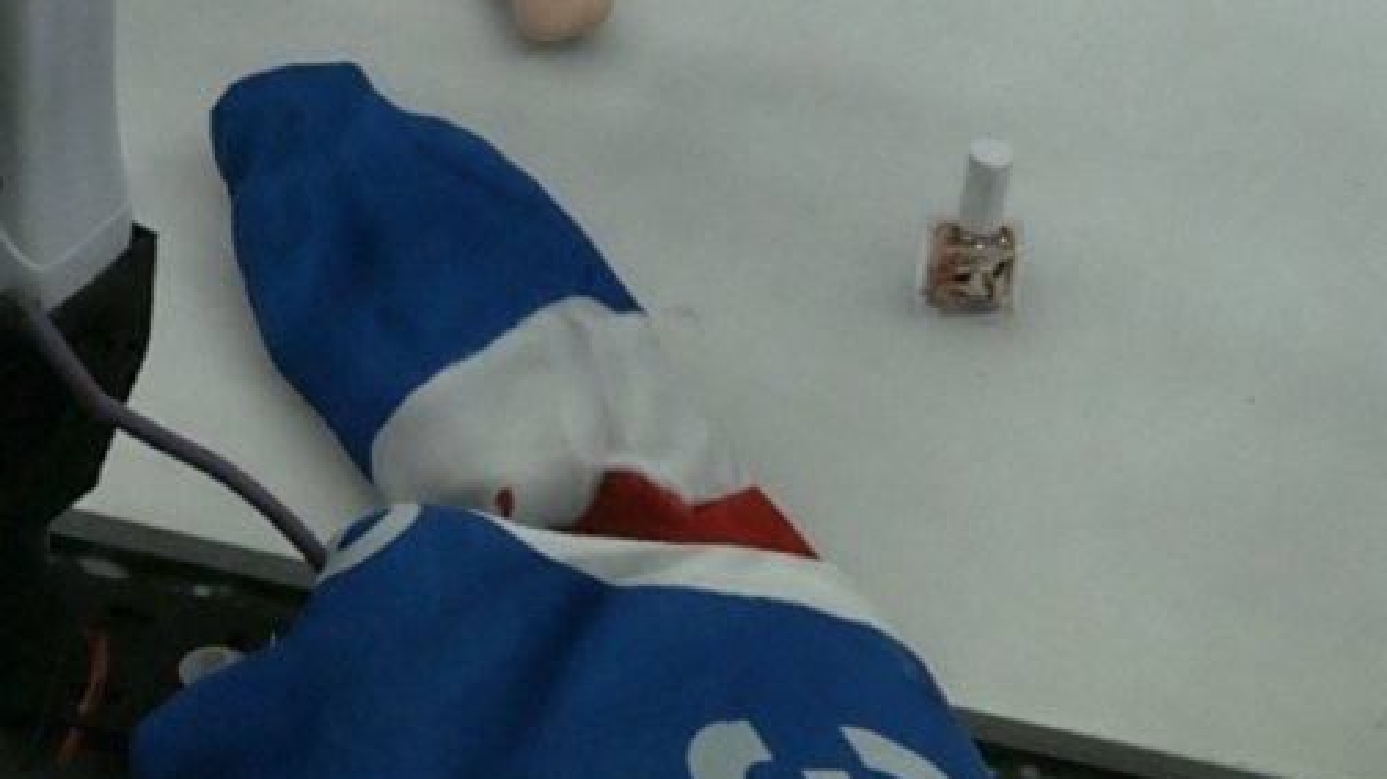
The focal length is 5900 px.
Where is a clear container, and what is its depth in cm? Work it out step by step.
Position in the image: (997, 276)
Endpoints: (917, 265), (1023, 271)
Size in the image = √((1023 - 917)² + (271 - 265)²) = 106 px
Actual size ≈ 3.7 cm
Distance = focal length · actual size / size in the image = 5900 · 3.7 / 106 = 205.9 cm
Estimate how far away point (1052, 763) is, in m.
1.889
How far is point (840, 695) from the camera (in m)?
1.778
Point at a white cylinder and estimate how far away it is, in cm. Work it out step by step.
Position in the image: (994, 174)
Endpoints: (975, 233), (994, 140)
Size in the image = √((994 - 975)² + (233 - 140)²) = 95 px
Actual size ≈ 3.3 cm
Distance = focal length · actual size / size in the image = 5900 · 3.3 / 95 = 204.9 cm
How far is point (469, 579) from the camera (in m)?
1.781
